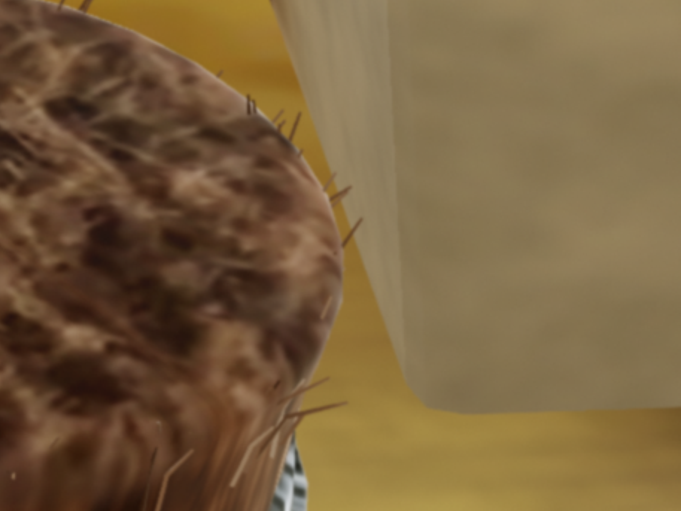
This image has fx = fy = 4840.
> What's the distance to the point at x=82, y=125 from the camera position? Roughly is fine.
Approximately 0.50 metres.
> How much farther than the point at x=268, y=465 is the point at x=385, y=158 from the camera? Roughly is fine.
Just about 0.08 metres.
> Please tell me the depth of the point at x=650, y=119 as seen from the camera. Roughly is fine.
Depth: 0.55 metres.
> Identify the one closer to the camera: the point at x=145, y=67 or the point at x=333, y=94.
That's the point at x=145, y=67.
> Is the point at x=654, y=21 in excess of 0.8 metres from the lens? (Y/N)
N
